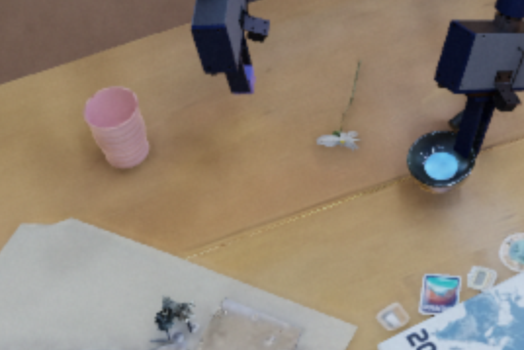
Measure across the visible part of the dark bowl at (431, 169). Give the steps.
True size ≈ 9.1 cm
Edges: (406, 162), (475, 162)
Size in pixels = 475 - 406 = 69 px
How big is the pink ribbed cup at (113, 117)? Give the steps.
True size ≈ 12.0 cm
Edges: (104, 88), (130, 167)
Size in pixels = sqrt((130 - 104)^2 + (167 - 88)^2) = 83 px
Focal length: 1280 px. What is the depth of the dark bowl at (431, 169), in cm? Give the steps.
Depth = focal length * true size / size in pixels = 1280 * 9.1 / 69 = 168.8 cm
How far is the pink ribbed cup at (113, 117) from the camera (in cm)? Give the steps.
Depth = focal length * true size / size in pixels = 1280 * 12.0 / 83 = 185.1 cm
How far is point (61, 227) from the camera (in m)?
1.79
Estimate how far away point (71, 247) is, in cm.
176.9
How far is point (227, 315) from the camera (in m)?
1.67
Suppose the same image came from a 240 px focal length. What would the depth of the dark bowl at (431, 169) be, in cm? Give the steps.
Depth = focal length * true size / size in pixels = 240 * 9.1 / 69 = 31.7 cm
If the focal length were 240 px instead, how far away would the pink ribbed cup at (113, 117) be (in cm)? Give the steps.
Depth = focal length * true size / size in pixels = 240 * 12.0 / 83 = 34.7 cm
